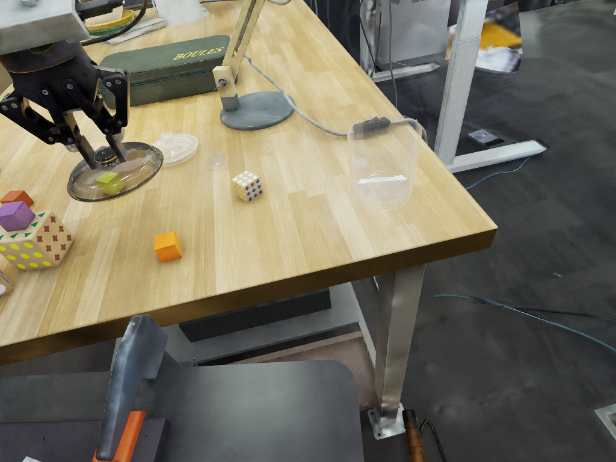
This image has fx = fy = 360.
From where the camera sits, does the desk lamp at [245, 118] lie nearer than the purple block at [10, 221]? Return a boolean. False
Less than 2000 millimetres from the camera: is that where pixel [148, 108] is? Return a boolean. True
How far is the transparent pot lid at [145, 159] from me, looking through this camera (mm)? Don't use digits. Four hundred fifty-two millimetres
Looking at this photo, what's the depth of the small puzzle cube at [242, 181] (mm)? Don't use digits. Four hundred ninety-nine millimetres
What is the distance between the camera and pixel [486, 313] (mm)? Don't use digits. One thousand one hundred forty-seven millimetres
